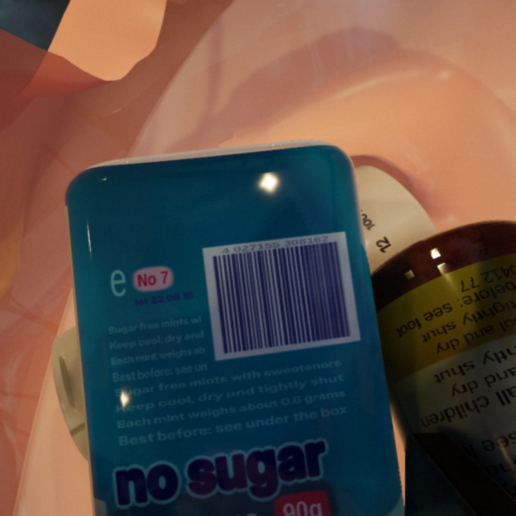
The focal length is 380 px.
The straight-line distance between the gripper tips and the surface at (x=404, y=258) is 5.8 cm.
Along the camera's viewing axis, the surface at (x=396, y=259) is 8.4 cm out.
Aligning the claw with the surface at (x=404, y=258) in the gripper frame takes 4.2 cm right and 4.0 cm up.
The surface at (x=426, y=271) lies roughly 5.9 cm from the fingertips.
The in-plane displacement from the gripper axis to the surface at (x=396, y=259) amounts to 4.0 cm right and 3.9 cm up.
